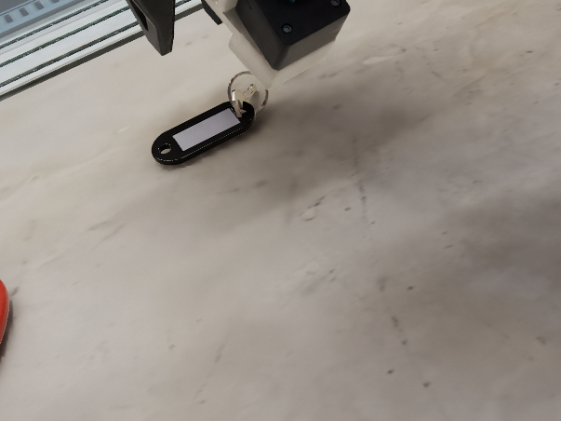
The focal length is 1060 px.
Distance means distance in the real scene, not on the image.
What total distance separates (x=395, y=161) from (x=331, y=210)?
3.6 cm

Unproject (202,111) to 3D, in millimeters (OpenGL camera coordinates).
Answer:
(-37, 47, -505)

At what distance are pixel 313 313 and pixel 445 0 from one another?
0.23m

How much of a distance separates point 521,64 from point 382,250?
5.03 inches

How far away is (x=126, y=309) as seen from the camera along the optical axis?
0.39 meters

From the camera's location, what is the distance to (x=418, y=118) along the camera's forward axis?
0.44m

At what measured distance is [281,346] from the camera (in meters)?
0.35

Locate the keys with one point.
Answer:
(181, 151)

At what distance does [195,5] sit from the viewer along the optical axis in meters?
0.62

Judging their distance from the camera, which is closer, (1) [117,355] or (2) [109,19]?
(1) [117,355]

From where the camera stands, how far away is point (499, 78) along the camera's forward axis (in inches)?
17.72

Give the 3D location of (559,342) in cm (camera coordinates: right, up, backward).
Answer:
(8.1, -3.8, -31.4)

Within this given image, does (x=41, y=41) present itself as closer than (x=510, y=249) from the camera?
No

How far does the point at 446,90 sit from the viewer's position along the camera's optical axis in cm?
45.4

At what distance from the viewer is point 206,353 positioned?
354mm

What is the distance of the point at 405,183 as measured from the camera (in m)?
0.41

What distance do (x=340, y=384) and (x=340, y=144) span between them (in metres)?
0.14

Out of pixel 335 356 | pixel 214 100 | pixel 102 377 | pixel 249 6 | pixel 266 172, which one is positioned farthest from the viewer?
pixel 214 100
